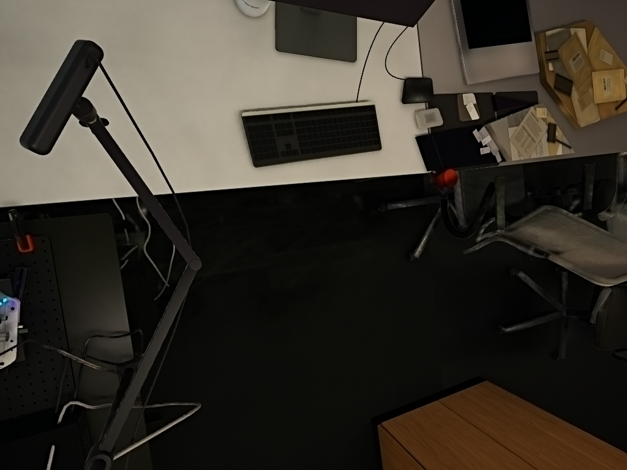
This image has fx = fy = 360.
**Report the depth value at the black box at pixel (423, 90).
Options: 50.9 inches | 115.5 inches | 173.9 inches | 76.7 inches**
50.9 inches

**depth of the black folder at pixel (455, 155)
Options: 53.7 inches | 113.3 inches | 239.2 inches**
53.7 inches

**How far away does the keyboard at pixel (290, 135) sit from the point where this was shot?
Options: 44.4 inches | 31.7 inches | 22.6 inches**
44.4 inches

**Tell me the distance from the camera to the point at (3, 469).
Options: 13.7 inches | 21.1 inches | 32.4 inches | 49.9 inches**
32.4 inches

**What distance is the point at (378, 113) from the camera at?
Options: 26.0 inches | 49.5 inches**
49.5 inches

